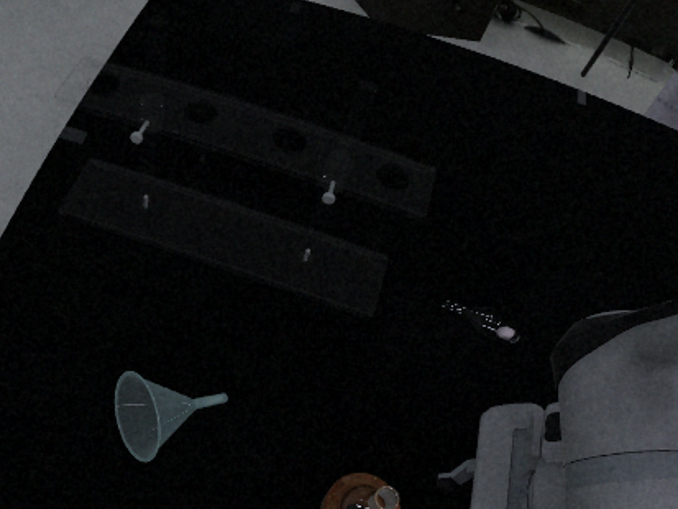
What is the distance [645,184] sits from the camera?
3.816 feet

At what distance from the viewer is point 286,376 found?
30.84 inches

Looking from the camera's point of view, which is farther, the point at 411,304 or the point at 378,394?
the point at 411,304

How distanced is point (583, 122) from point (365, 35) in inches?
16.09

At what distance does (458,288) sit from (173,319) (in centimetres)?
36.4

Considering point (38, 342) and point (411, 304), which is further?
point (411, 304)

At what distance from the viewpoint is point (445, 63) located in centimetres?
120.9

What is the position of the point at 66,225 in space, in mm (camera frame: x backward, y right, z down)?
(-833, -329, -41)

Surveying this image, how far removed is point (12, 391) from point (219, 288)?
0.265 m

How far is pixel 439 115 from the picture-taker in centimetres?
111.6

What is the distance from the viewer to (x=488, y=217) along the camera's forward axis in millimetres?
1009

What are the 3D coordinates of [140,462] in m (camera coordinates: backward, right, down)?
(-0.685, -0.202, 0.206)

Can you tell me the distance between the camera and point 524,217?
3.375ft

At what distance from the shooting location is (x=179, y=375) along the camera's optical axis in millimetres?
754

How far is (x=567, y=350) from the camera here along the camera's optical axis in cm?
49.9

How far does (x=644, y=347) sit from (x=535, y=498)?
0.187 metres
